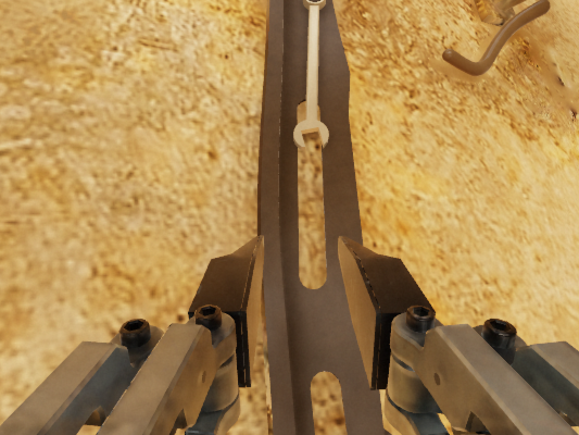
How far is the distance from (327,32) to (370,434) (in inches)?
10.45

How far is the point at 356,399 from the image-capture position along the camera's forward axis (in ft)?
0.62

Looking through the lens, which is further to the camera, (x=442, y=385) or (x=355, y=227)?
(x=355, y=227)

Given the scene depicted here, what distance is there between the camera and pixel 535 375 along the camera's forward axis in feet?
0.18

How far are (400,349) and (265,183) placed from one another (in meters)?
0.15

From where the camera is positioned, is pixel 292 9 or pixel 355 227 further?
pixel 292 9

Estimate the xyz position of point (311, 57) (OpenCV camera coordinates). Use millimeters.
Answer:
(15, -115, 269)

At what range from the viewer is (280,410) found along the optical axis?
17.0 cm

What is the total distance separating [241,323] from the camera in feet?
0.27

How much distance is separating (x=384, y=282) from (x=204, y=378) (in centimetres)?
4.8

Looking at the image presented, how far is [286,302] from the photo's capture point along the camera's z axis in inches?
8.16

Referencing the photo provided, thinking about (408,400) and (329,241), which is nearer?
(408,400)

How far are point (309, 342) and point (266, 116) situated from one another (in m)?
0.13

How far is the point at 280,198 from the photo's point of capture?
23.2 cm

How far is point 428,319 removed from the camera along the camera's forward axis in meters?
0.07

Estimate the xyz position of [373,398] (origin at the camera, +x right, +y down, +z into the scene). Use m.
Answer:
(0.042, 0.091, 0.190)

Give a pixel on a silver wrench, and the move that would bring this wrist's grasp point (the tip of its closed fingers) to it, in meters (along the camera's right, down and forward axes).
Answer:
[313, 12], offset (0.014, -0.165, 0.146)

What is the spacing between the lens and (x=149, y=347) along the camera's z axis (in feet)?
0.22
